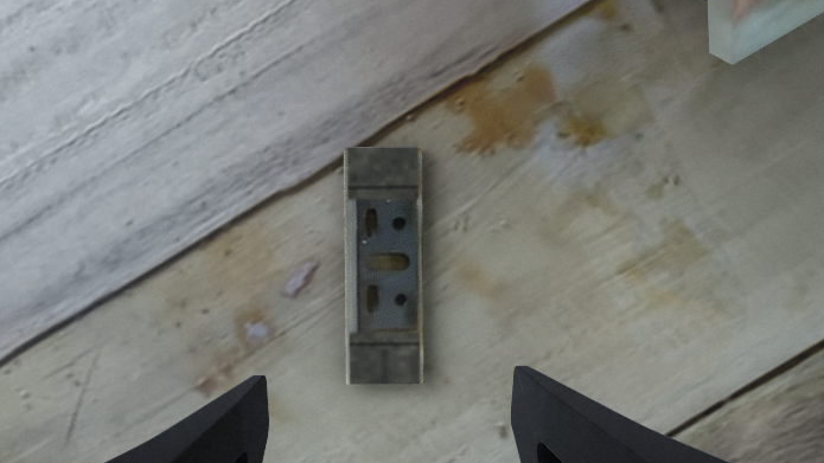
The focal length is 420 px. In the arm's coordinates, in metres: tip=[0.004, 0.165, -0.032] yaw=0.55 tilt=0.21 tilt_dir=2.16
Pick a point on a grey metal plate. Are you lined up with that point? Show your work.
Grey metal plate: pixel (375, 227)
Going straight down, the gripper lands at: (386, 318)
Error right in the picture ~ -0.004 m
Error up in the picture ~ 0.030 m
Picture right, in the arm's axes = (cos(yaw), sin(yaw)) = (cos(0.55), sin(0.55)) = (0.853, 0.523)
Picture up, in the arm's axes = (-sin(yaw), cos(yaw)) = (-0.523, 0.853)
Move = error right * picture right + error up * picture up = -0.004 * (0.853, 0.523) + 0.030 * (-0.523, 0.853) = (-0.019, 0.023) m
Target = tip + move = (0.004, 0.165) + (-0.019, 0.023) = (-0.015, 0.188) m
Length of the move = sqrt((-0.019)**2 + 0.023**2) = 0.030 m
Lined up (within 0.02 m)? 0.030 >= 0.02, so no
